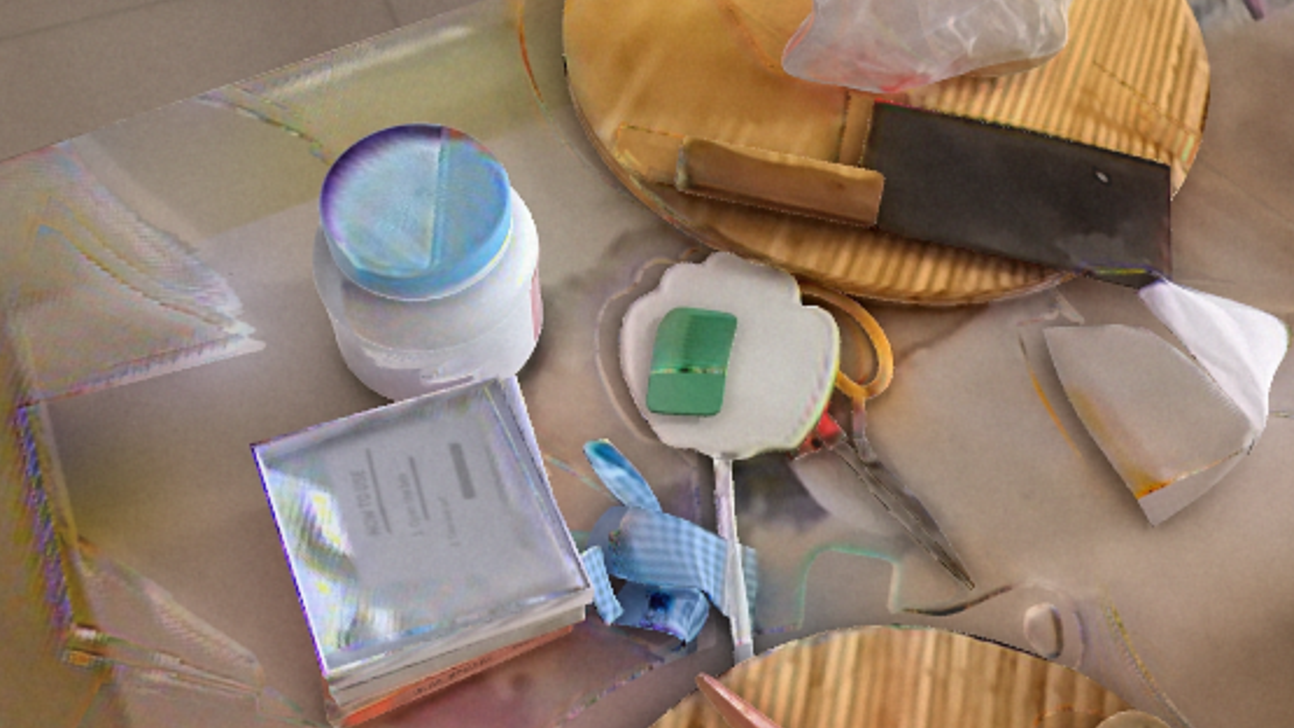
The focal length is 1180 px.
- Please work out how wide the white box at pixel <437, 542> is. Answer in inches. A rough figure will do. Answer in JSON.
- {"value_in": 5}
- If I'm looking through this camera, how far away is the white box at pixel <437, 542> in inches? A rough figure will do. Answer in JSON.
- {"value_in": 22}
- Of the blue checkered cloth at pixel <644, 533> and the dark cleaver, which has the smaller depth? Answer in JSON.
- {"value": "blue checkered cloth"}
